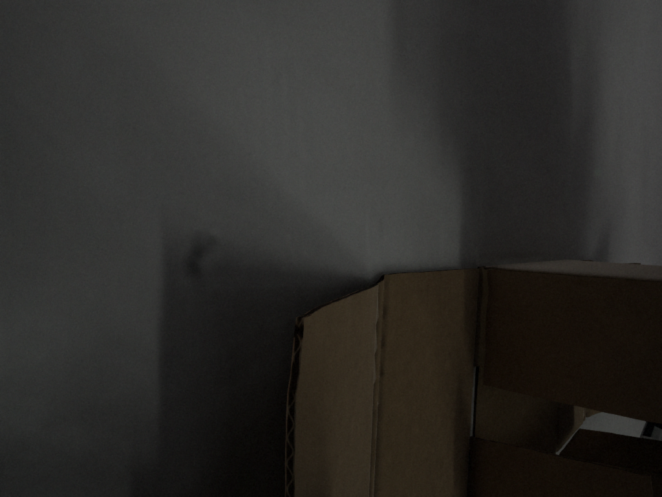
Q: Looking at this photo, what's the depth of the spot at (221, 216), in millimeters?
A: 93 millimeters
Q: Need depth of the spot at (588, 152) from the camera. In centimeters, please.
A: 29.9 centimeters
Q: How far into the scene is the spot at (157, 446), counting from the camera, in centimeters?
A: 8.5 centimeters
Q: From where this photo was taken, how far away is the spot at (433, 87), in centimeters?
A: 15.2 centimeters
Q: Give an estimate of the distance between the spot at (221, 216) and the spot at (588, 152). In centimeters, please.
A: 27.1 centimeters
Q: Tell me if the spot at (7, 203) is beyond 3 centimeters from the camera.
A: Yep
